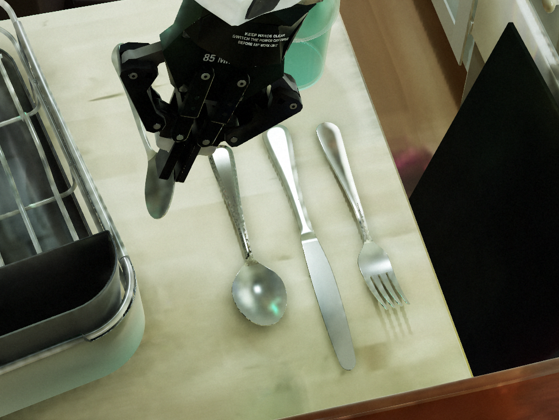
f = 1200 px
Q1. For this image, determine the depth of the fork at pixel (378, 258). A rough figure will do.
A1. 3ft

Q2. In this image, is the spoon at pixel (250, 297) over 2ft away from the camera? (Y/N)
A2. Y

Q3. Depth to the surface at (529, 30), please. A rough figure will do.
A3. 6ft

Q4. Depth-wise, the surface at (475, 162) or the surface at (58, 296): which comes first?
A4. The surface at (58, 296)

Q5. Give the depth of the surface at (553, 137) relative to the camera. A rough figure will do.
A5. 5ft

